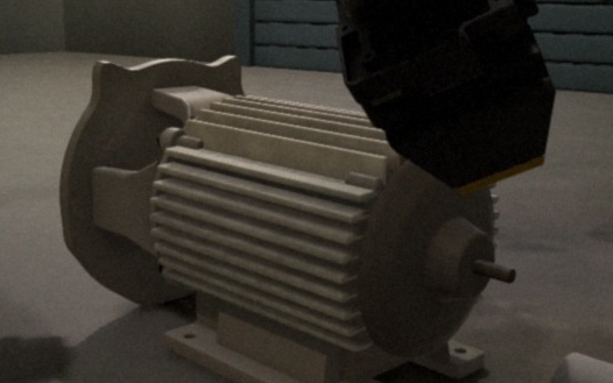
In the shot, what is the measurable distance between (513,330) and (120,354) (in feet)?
0.989

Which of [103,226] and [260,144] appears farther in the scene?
[103,226]

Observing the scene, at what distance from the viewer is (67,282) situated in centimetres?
78.9

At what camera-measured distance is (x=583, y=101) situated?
7.255 ft

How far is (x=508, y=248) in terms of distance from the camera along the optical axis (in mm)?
915

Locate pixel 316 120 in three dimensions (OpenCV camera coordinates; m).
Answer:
(0.006, -0.046, 0.567)

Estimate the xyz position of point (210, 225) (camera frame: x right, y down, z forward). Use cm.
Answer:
(-6.4, 2.3, 58.9)

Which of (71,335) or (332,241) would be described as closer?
(332,241)

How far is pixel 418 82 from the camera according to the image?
30.0cm

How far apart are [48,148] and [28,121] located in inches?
12.88

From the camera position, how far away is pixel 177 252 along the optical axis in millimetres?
608

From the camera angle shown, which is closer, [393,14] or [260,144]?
[393,14]

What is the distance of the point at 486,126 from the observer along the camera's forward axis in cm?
31.0

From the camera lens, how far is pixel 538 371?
0.615 metres

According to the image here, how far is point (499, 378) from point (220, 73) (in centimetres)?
33.3

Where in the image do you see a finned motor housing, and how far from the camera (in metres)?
(293,233), 0.533 metres

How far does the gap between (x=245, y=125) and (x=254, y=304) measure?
121 mm

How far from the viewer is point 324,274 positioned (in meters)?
0.502
